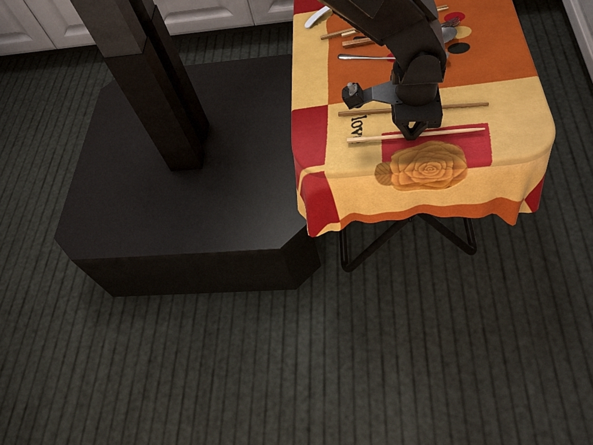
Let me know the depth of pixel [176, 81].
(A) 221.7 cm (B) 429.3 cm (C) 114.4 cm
(C) 114.4 cm
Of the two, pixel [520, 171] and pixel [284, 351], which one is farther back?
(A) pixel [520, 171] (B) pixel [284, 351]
(B) pixel [284, 351]
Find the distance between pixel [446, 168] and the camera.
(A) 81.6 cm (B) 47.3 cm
(A) 81.6 cm
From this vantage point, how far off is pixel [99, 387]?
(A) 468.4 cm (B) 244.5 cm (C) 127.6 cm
(C) 127.6 cm
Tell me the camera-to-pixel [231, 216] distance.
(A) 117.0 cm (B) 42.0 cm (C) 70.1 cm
(A) 117.0 cm
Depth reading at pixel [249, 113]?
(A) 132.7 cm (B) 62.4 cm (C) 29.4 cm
(A) 132.7 cm
